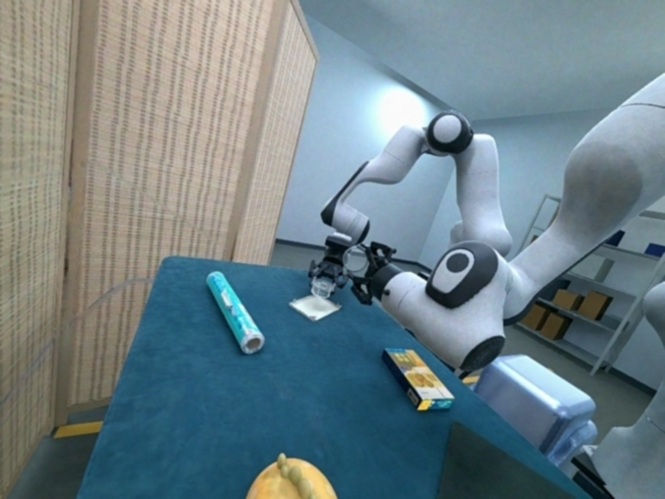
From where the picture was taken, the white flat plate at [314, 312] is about 76.7 centimetres away.
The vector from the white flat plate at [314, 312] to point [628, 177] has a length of 66.5 centimetres.
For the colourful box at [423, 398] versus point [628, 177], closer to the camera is point [628, 177].
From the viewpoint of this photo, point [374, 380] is 55.9 centimetres away.
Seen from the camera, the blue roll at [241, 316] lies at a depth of 56.3 centimetres.
